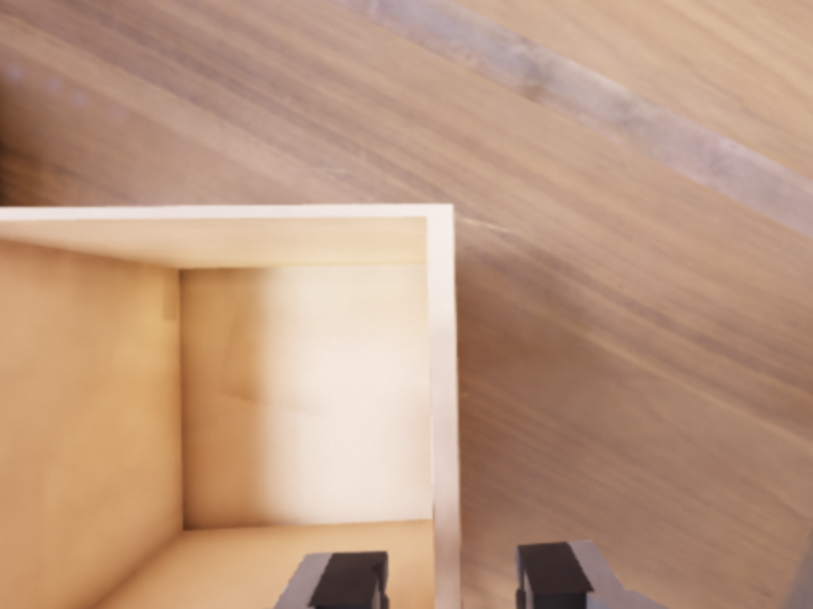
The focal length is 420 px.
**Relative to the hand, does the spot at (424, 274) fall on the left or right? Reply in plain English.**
Horizontally, the spot at (424, 274) is offset from the gripper to the left.

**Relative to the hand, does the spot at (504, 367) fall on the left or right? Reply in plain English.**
Horizontally, the spot at (504, 367) is offset from the gripper to the right.

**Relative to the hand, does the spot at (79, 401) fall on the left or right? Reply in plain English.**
Horizontally, the spot at (79, 401) is offset from the gripper to the left.

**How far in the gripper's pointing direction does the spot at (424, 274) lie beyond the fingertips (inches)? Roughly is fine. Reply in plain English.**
Along the tool axis, the spot at (424, 274) sits beyond the tool tip by 4 in.

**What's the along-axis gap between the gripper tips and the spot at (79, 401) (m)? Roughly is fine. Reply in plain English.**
Along where the gripper points, the separation between its tips and the spot at (79, 401) is 0.04 m.

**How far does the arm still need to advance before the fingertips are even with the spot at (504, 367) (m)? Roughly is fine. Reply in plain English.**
Ignoring sideways offset, the spot at (504, 367) is ahead of the fingertips along the tool axis by 0.09 m.

